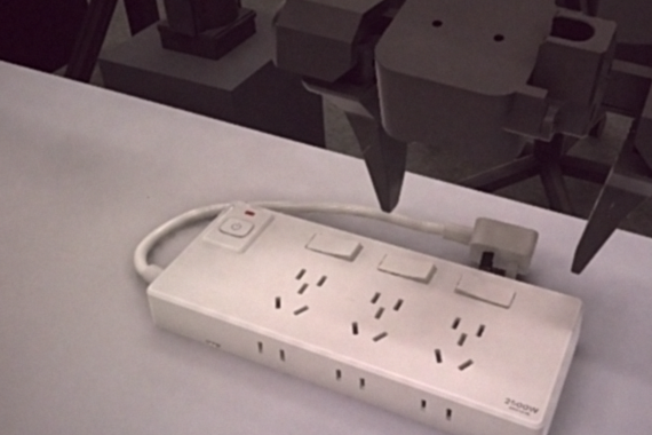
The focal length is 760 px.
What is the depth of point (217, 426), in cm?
35.8
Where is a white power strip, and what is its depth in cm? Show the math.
Location: (245, 271)
Endpoints: (179, 254), (563, 383)
Span in the image = sqrt((563 - 179)^2 + (383 - 254)^2) = 405 px
Physical span: about 21.1 cm
Distance from the camera = focal length * physical span / span in the image = 760 * 21.1 / 405 = 39.6 cm
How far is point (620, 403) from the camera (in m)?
0.366
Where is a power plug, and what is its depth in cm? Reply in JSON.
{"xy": [499, 247], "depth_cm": 41.0}
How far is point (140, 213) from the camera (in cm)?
48.6
